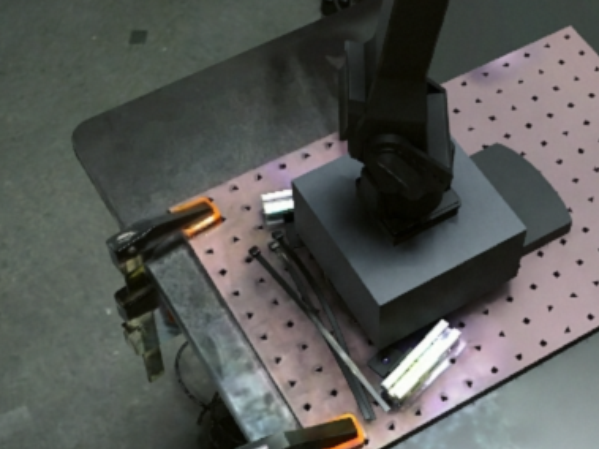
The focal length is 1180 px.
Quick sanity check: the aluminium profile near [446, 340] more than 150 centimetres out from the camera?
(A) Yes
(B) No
(B)

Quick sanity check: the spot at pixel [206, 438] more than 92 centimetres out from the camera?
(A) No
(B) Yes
(B)

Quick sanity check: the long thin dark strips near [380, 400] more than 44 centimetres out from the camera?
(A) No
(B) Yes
(B)

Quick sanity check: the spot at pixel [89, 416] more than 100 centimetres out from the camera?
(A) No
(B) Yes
(B)

